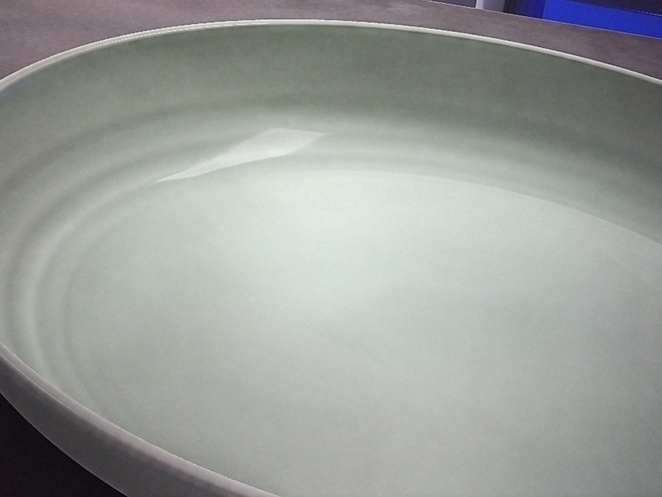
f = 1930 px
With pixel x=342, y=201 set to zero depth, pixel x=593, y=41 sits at 116 mm.
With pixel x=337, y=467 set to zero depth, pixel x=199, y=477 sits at -49 mm.
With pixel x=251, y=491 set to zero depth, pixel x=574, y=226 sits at 144 mm.
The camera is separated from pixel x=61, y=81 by 386 mm.
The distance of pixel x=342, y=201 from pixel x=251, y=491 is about 146 mm.
